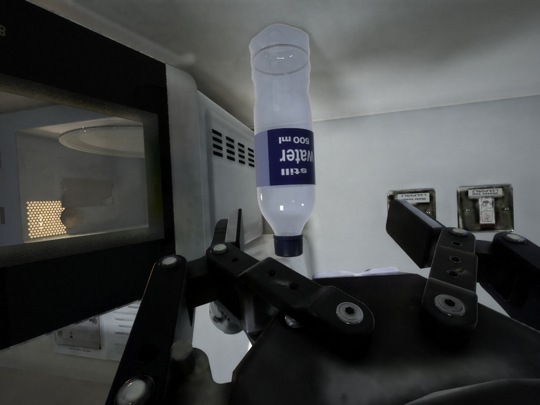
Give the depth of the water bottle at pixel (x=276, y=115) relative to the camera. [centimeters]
24.7 cm.
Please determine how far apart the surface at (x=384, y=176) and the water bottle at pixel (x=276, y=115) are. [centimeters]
36.6 cm.
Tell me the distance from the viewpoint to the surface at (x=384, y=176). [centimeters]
53.5 cm.
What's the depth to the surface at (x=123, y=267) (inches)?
9.4 in.
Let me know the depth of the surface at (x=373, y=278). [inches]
3.5 in.
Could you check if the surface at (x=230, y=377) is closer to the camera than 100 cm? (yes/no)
Yes.
